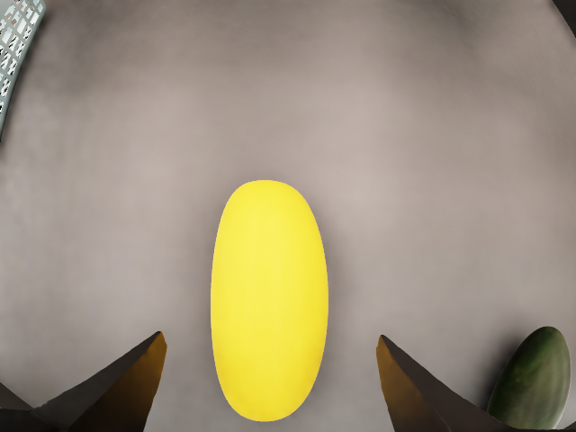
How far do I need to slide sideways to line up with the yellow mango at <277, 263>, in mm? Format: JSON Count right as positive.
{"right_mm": 3}
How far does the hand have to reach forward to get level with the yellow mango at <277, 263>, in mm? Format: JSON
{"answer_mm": 21}
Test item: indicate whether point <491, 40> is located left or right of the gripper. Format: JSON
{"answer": "right"}
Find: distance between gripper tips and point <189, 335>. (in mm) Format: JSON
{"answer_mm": 82}
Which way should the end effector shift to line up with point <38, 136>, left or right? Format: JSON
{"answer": "left"}
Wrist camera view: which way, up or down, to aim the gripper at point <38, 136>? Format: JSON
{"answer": "up"}
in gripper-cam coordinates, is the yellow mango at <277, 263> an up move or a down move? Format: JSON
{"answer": "up"}
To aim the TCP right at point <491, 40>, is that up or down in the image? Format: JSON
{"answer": "up"}
